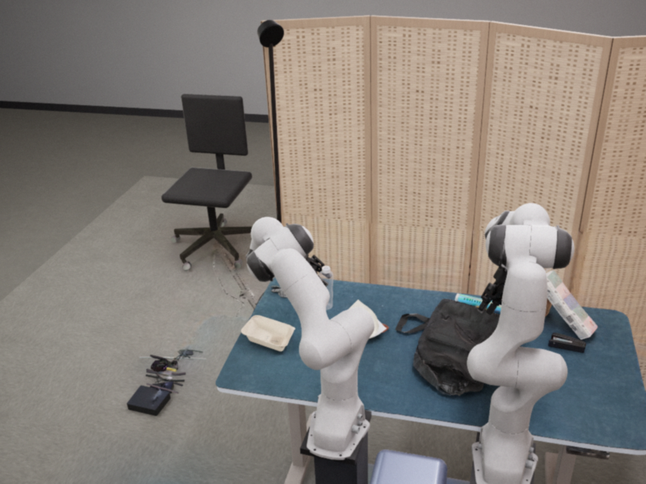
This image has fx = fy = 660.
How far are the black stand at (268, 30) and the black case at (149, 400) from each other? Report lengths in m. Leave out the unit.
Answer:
1.83
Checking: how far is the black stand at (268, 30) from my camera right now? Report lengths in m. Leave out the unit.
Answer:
2.62
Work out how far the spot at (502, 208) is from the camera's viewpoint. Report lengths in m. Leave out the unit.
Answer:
2.86
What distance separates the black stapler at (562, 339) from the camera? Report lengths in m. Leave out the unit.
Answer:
2.37
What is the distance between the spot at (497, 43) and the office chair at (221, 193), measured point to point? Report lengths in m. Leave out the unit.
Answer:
2.11
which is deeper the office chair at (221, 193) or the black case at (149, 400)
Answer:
office chair
